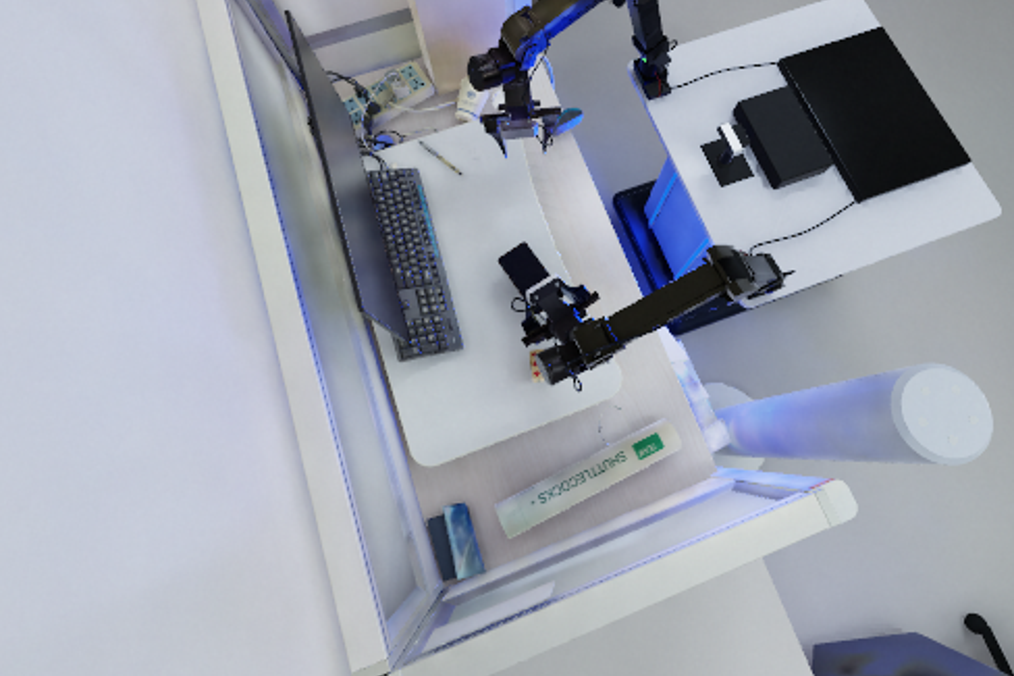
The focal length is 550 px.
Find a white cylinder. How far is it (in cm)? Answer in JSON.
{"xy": [900, 404], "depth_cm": 83.5}
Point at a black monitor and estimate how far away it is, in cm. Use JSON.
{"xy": [375, 277], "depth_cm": 92.9}
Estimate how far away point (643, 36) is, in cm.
119.8
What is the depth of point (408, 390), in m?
1.13
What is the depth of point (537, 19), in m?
0.98
